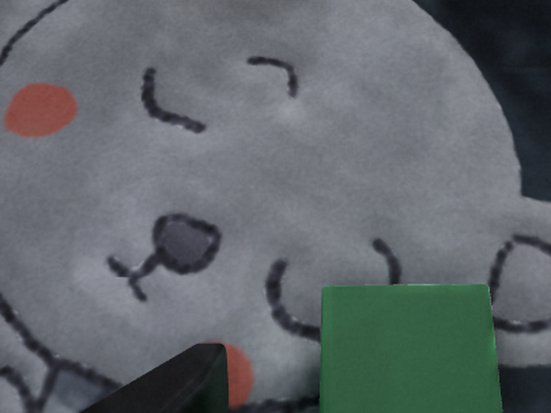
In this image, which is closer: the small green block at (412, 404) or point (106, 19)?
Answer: Going with the small green block at (412, 404).
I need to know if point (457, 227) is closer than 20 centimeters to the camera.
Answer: yes
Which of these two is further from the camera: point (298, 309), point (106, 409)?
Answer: My answer is point (298, 309).
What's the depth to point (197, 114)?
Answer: Its depth is about 18.6 centimeters.
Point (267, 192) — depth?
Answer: I'd say 17.3 centimeters.
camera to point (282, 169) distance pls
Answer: Looks like 17.6 centimeters.
